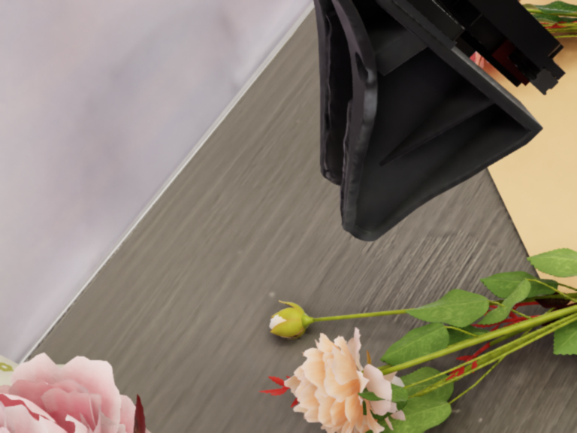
Q1. From the camera's point of view, is the peach flower at [364, 405] or point [130, 7] farther away? Answer in JSON.
A1. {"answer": "point [130, 7]"}

Q2. How much distance separates the camera from point [340, 353] (centimeters)? Roughly is fine. Answer in JSON.
A2. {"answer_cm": 54}

Q3. Distance of point [206, 155] from the lens (centimeters)? Roughly is fine. Answer in JSON.
A3. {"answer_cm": 84}

Q4. i need the depth for point [160, 295]
Answer in centimeters. Roughly is fine. Answer in JSON.
A4. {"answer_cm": 75}

